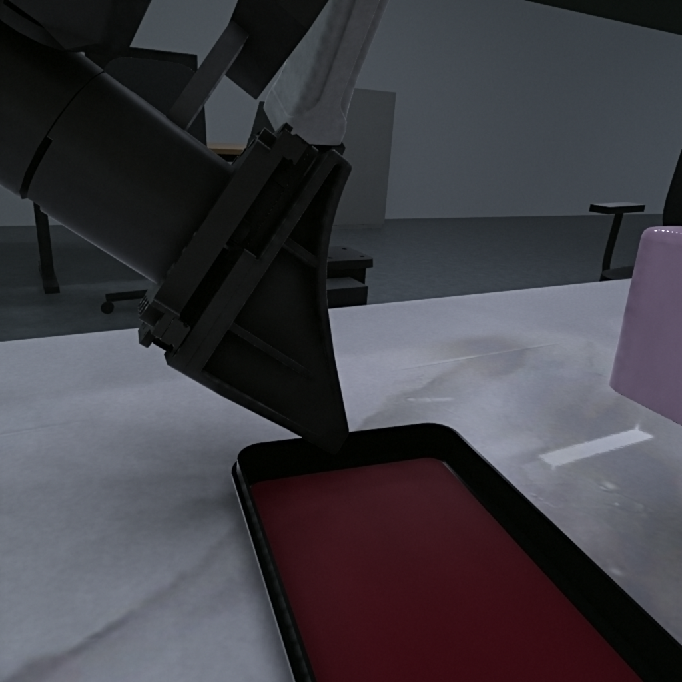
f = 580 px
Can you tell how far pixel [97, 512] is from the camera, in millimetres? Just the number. 233
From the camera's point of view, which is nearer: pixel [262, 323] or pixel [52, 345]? pixel [262, 323]
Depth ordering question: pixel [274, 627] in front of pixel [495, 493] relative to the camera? Yes.
